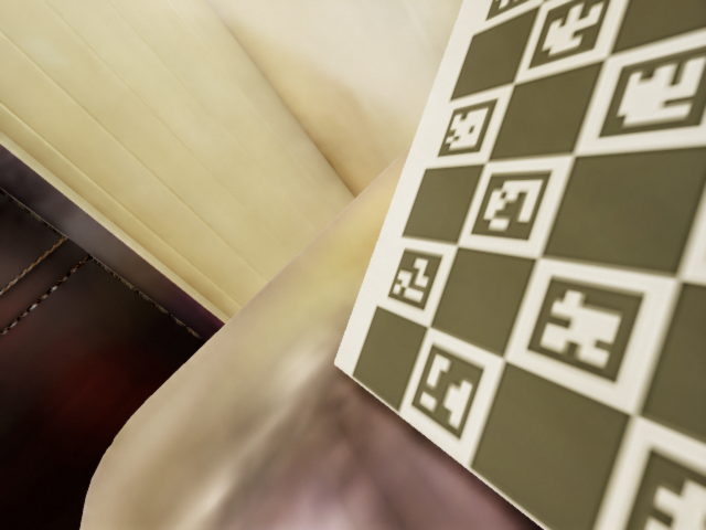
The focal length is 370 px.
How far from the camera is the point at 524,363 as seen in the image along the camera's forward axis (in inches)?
2.44

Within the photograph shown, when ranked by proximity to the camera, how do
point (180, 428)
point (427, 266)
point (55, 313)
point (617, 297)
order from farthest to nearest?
point (55, 313) → point (180, 428) → point (427, 266) → point (617, 297)

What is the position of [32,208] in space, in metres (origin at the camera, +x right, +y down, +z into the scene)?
(-0.202, -0.036, 0.232)

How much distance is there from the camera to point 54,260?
0.791 feet

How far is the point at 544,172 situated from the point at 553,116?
0.012m

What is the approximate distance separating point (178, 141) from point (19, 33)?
267 mm

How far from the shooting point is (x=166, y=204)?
739 mm

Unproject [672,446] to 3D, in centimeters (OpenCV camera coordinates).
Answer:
(3.9, 2.2, 4.5)

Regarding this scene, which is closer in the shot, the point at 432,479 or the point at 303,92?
the point at 432,479

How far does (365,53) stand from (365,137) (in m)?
0.185

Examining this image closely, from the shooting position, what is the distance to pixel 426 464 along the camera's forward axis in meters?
0.072

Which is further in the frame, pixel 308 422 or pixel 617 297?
pixel 308 422

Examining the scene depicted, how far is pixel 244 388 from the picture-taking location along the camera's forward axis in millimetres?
127

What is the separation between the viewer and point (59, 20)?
0.615m

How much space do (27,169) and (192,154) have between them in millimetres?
568

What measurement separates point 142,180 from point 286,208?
0.988 ft

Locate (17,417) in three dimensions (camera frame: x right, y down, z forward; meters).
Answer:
(-0.216, 0.098, 0.237)

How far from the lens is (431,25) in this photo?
465 millimetres

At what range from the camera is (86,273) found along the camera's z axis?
24.7cm

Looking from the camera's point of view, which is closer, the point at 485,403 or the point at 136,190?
the point at 485,403

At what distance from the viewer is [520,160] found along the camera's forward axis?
7.5 cm

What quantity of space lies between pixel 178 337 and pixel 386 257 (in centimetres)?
24.2

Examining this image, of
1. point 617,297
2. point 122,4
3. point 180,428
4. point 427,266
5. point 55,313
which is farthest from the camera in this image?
point 122,4
